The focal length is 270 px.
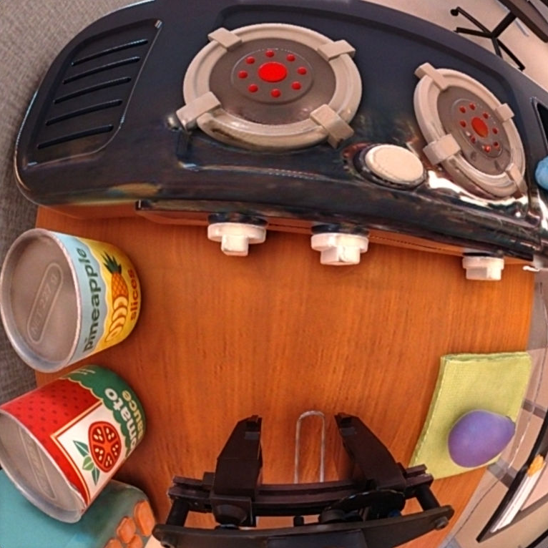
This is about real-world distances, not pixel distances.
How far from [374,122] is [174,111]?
0.090 m

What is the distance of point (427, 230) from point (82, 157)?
16.7 cm

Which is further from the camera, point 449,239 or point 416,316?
point 416,316

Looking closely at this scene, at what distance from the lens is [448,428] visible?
13.5 centimetres

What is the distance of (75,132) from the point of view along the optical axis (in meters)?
0.101

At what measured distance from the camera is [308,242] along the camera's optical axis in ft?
0.469

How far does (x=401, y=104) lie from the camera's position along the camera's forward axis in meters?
0.103

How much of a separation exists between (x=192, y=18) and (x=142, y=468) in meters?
0.294

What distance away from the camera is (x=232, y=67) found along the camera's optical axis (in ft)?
0.321

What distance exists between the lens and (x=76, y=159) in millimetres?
97

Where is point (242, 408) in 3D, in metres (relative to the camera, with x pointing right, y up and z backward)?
(-0.019, -0.078, -0.142)

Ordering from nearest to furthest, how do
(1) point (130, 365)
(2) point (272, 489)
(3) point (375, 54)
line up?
(2) point (272, 489)
(3) point (375, 54)
(1) point (130, 365)

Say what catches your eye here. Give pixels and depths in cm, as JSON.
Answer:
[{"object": "purple toy eggplant", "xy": [483, 426], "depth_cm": 10.5}, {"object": "tomato sauce can", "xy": [96, 428], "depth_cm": 9.5}]

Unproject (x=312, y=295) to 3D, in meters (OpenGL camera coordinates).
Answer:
(0.021, -0.011, -0.143)

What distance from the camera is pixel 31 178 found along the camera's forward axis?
97mm

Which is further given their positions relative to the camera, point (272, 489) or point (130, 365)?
point (130, 365)

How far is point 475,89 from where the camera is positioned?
9.8 centimetres
